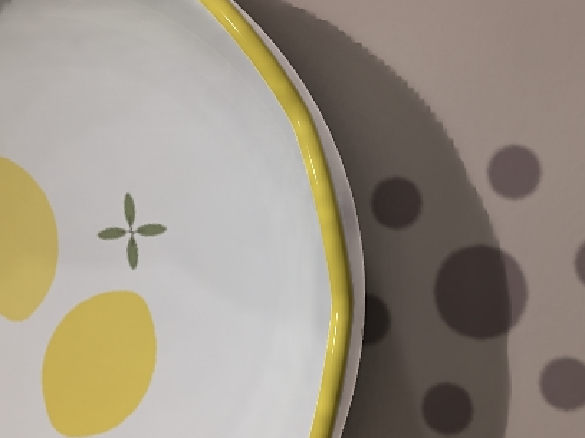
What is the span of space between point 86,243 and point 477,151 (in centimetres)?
8.4

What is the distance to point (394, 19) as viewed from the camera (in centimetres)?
22.8

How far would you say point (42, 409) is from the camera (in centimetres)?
25.3

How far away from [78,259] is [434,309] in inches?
2.99

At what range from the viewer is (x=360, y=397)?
23.2 centimetres

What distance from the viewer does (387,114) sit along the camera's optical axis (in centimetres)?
22.9

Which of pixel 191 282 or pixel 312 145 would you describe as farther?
pixel 191 282

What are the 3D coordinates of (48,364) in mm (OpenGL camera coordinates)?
(-51, -31, -252)

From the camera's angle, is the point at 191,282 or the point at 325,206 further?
the point at 191,282

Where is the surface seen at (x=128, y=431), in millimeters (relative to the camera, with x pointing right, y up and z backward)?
(-34, -44, -246)

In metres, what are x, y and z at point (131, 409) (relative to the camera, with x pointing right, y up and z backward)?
(-0.033, -0.040, -0.245)

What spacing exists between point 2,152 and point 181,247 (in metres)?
0.04

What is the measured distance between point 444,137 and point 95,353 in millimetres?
86

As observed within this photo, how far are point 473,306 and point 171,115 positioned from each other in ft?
0.24

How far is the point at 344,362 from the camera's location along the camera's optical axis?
192 mm

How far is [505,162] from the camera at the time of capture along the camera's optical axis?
22.1 centimetres

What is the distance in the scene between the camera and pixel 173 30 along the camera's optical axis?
0.23 metres

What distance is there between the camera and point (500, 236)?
222 mm

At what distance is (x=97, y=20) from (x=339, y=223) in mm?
81

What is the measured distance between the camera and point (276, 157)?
0.23 metres
